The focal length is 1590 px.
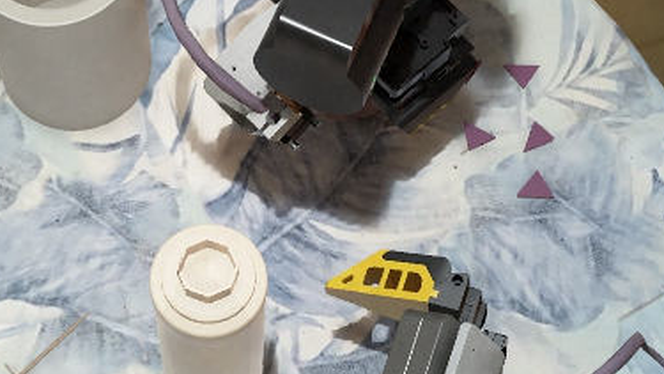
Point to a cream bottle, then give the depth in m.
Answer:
(209, 342), 0.768 m

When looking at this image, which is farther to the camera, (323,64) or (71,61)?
(71,61)

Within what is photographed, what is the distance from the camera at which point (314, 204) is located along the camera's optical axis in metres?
0.97

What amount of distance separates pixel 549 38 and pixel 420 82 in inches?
7.68

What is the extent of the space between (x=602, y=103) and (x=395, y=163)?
137 millimetres

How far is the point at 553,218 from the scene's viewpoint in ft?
3.21

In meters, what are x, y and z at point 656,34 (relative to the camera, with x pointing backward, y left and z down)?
(-1.865, -0.374, -0.176)

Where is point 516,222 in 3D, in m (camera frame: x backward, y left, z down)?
(-0.977, -0.111, 0.021)

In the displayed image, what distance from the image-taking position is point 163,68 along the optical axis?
1.00 m

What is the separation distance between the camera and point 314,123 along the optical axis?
847 mm

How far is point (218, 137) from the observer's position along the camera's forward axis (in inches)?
38.80

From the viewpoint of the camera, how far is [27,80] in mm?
919

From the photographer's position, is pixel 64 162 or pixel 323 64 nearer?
pixel 323 64

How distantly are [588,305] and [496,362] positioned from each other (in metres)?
0.21

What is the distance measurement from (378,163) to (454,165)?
0.05 metres

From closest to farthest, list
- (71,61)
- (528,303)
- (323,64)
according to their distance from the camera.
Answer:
(323,64), (71,61), (528,303)

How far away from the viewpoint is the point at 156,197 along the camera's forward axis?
96.9cm

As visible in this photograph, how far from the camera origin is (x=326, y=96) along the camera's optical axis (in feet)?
2.47
